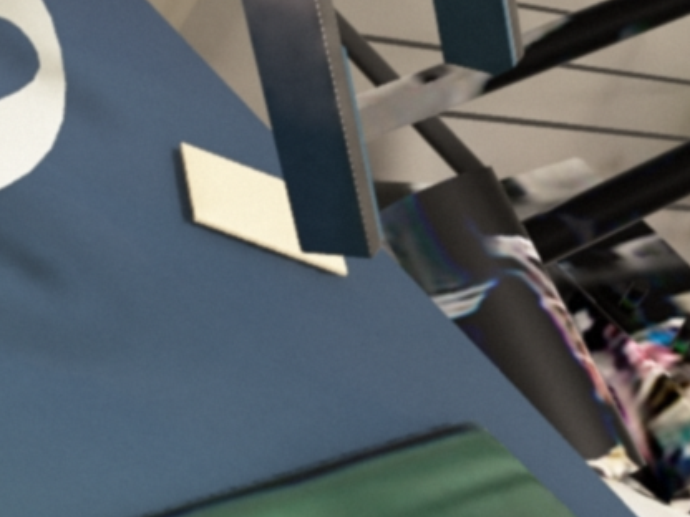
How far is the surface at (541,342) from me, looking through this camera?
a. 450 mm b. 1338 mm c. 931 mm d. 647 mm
b. 1338 mm
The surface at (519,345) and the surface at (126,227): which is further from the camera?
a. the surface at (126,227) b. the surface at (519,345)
b. the surface at (519,345)
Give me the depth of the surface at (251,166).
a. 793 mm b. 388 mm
a. 793 mm
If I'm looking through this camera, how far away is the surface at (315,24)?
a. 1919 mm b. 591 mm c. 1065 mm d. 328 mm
b. 591 mm
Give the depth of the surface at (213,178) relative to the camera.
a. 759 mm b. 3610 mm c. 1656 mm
a. 759 mm
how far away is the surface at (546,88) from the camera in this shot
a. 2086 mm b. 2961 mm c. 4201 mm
a. 2086 mm
